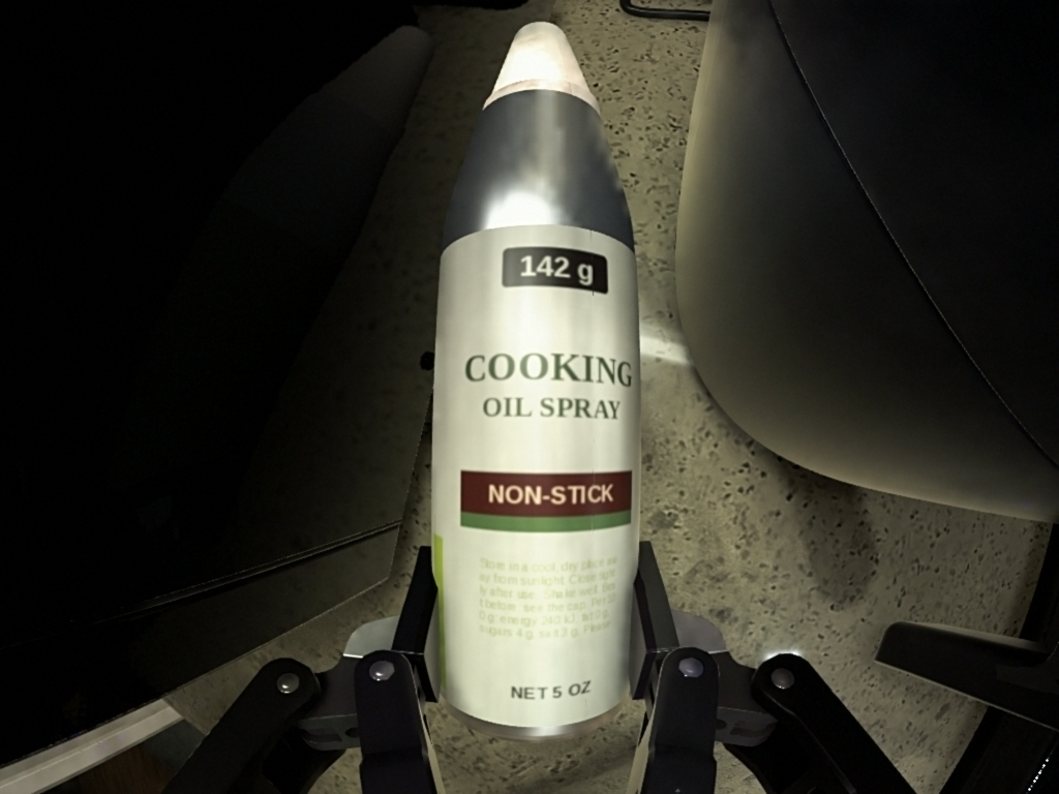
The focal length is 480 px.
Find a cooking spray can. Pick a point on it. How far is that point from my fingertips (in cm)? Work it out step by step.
Where the fingertips would meet: at (535, 564), depth: about 12.9 cm
Cooking spray can: at (540, 174), depth: about 10.4 cm
Forward = object depth - fingertip depth = 10.4 - 12.9 = -2.5 cm
Right of the fingertips: about 0.1 cm
Down from the fingertips: about -9.8 cm
Distance = sqrt(forward^2 + right^2 + down^2) = sqrt((-2.5)^2 + 0.1^2 + (-9.8)^2) = 10.1 cm
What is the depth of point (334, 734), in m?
0.079
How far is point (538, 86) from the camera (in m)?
0.117
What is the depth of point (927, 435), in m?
0.070
